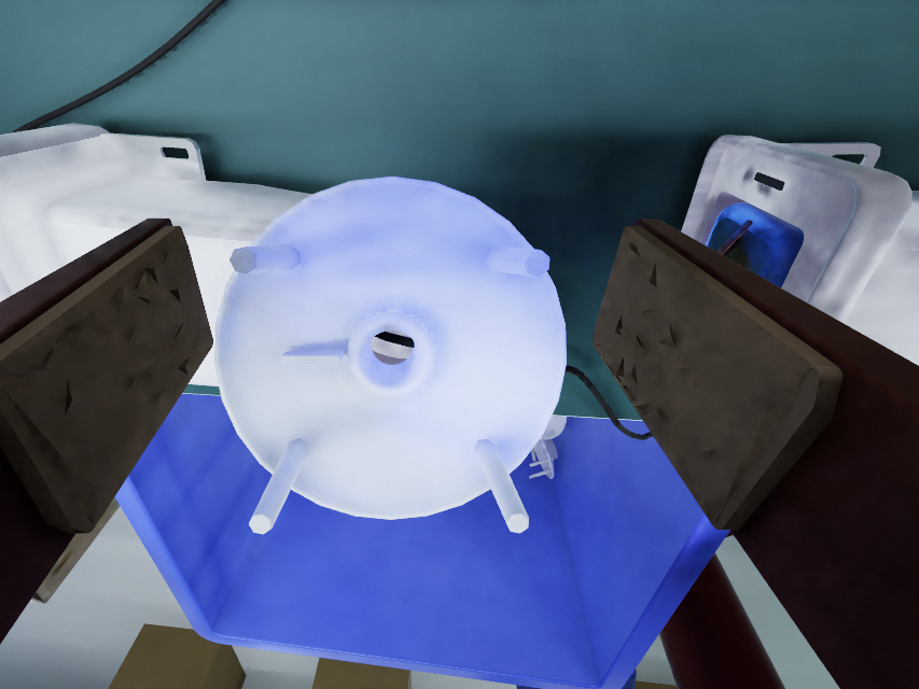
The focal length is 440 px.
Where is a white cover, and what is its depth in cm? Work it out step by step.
Location: (288, 392)
Opposite edges: (214, 355), (566, 354)
Apparent size = √((566 − 214)² + (355 − 354)²) = 352 px
Real size ≈ 8.5 cm
Distance from the camera = focal length × real size / apparent size = 440 × 8.5 / 352 = 10.6 cm
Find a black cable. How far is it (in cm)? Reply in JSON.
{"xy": [219, 2], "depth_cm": 13.0}
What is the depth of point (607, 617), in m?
0.475
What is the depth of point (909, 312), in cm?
10.9
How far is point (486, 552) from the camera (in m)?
0.613
